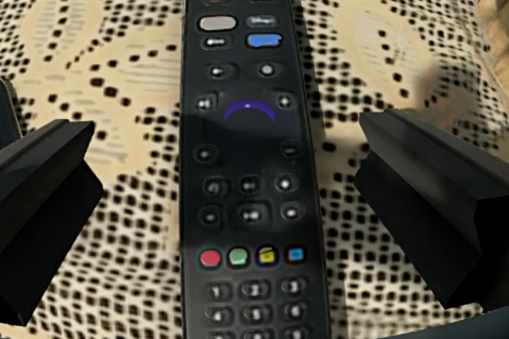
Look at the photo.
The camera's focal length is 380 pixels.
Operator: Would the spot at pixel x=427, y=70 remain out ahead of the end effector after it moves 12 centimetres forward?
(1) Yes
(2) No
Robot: (2) No
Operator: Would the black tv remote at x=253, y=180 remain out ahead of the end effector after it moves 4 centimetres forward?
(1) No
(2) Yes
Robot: (1) No
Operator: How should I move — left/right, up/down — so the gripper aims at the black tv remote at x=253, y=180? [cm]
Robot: 1 centimetre right, 2 centimetres down
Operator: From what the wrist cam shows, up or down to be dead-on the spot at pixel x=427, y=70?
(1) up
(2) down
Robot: (1) up
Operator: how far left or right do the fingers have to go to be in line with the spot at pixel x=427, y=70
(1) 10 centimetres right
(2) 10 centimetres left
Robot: (1) 10 centimetres right
